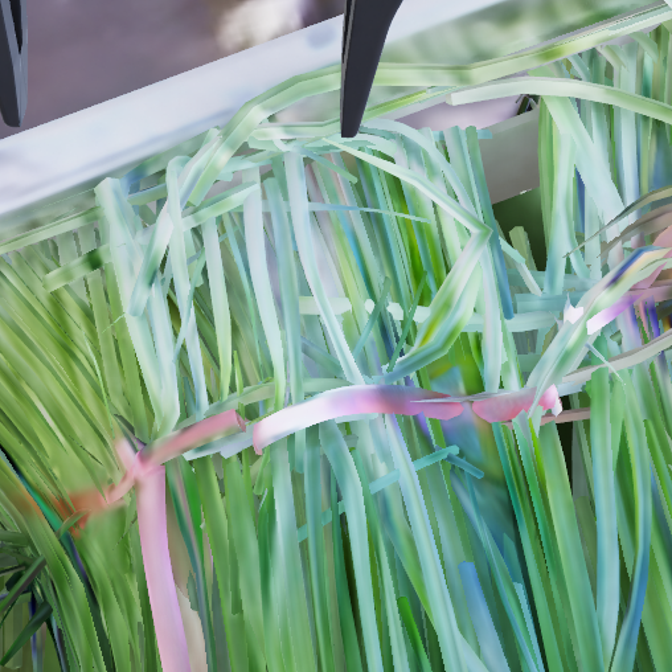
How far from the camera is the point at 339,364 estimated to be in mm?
530

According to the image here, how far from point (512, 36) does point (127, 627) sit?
0.201 metres

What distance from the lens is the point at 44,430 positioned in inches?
21.19

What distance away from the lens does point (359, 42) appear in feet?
1.354

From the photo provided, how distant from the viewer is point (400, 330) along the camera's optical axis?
0.547 m

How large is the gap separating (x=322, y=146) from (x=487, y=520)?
117mm

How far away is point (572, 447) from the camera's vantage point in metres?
0.613

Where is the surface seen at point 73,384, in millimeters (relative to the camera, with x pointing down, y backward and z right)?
(13, -534, -71)

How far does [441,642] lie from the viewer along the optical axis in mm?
483

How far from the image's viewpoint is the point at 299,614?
19.04 inches

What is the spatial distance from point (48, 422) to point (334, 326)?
8.3 centimetres

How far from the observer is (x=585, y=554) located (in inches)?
23.43

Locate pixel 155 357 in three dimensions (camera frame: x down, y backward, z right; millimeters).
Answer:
(6, -524, -48)

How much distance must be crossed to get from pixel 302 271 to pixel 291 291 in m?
0.023

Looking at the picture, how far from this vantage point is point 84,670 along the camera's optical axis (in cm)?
50.9

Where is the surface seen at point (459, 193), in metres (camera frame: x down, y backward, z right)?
(-0.041, -0.573, 0.036)
